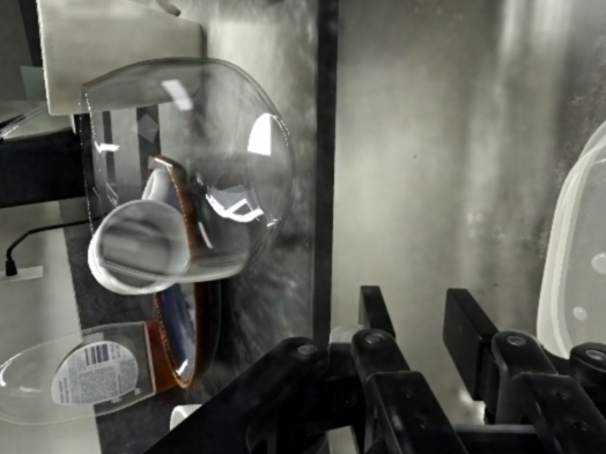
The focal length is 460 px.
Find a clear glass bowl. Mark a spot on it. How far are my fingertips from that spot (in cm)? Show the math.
Where the fingertips would meet: at (410, 312), depth ≈ 16.9 cm
Clear glass bowl: at (224, 171), depth ≈ 19.9 cm
Forward = object depth - fingertip depth = 19.9 - 16.9 = 3.0 cm
Right of the fingertips ≈ -7.5 cm
Down from the fingertips ≈ -5.4 cm
Distance = √(forward² + right² + down²) = √(3.0² + (-7.5)² + (-5.4)²) = 9.7 cm
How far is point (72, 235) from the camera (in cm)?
124.0
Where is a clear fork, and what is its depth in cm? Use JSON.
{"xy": [12, 125], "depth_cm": 33.5}
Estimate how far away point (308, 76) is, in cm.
22.9
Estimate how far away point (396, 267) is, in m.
0.277
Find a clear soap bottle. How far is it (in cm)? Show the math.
Position in the image: (115, 361)
Edge pixels: (59, 337), (83, 419)
Apparent size = √((83 - 59)² + (419 - 337)²) = 85 px
Physical size ≈ 9.2 cm
Distance from the camera = focal length · physical size / apparent size = 460 · 9.2 / 85 = 49.8 cm
